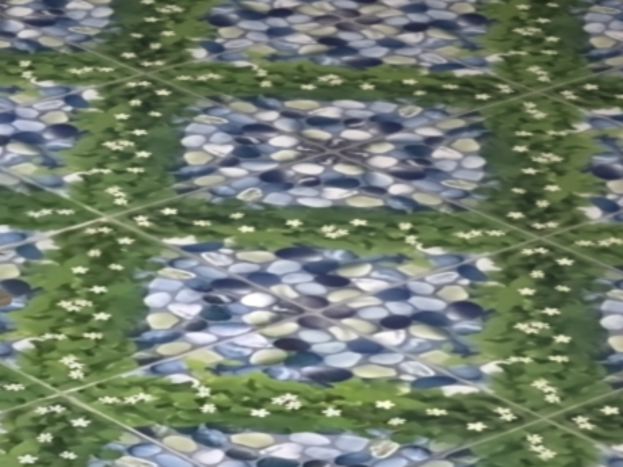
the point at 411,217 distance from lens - 17.1 feet
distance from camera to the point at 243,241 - 16.8 feet
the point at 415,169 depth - 17.7 feet
